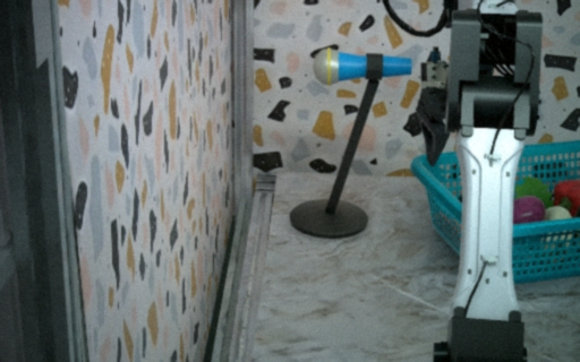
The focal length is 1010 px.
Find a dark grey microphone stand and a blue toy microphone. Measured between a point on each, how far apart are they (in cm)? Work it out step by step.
Dark grey microphone stand: at (314, 213), depth: about 152.4 cm
Blue toy microphone: at (334, 70), depth: about 133.8 cm
Difference across the image: about 19.6 cm
Depth difference = 152.4 - 133.8 = 18.6 cm
Straight-line distance = sqrt(difference across the image^2 + depth difference^2) = sqrt(19.6^2 + 18.6^2) = 27.0 cm
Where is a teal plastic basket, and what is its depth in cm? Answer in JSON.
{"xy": [565, 264], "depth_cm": 136.7}
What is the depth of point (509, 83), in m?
1.023
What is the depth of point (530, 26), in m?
1.012
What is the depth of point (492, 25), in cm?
104.3
